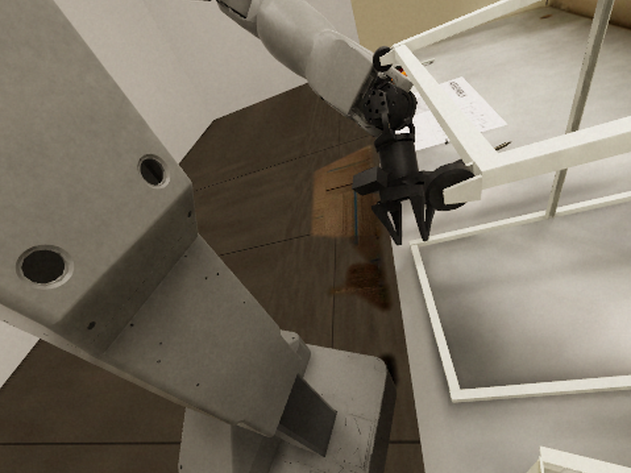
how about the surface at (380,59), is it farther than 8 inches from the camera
yep
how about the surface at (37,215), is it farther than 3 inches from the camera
yep
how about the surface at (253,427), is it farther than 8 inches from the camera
yep
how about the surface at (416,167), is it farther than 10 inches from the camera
yep
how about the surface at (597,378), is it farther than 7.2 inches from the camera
yep
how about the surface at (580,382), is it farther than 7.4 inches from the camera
yep
